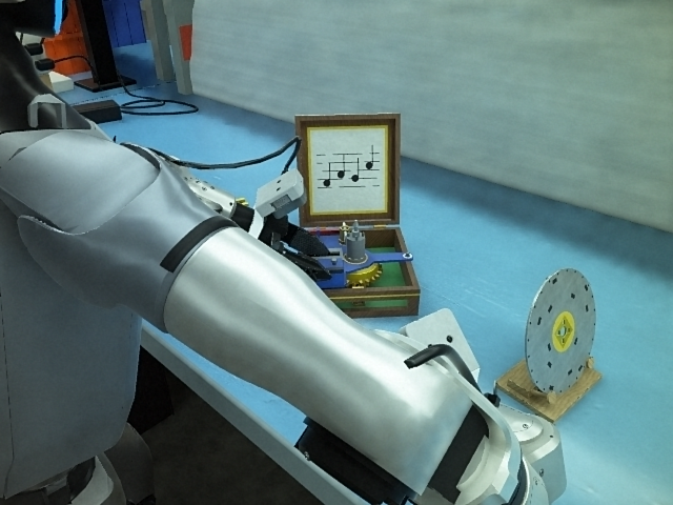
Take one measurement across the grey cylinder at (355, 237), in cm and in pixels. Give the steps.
Physical size ≈ 5.8 cm
Edges: (355, 220), (355, 262)
Size in pixels = 262 - 220 = 42 px
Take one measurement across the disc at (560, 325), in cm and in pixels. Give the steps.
Physical size ≈ 12.7 cm
Edges: (551, 391), (569, 268)
Size in pixels = √((569 - 551)² + (391 - 268)²) = 124 px
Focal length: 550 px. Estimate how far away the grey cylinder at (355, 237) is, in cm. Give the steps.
Depth = focal length · physical size / size in pixels = 550 · 5.8 / 42 = 76.0 cm
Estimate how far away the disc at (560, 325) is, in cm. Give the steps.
Depth = focal length · physical size / size in pixels = 550 · 12.7 / 124 = 56.3 cm
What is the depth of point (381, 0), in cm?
110.8
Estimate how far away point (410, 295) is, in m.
0.691
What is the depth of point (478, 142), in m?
1.049
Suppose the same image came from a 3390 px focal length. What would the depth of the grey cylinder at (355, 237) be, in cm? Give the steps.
Depth = focal length · physical size / size in pixels = 3390 · 5.8 / 42 = 468.1 cm
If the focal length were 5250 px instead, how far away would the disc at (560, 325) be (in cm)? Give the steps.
Depth = focal length · physical size / size in pixels = 5250 · 12.7 / 124 = 537.7 cm
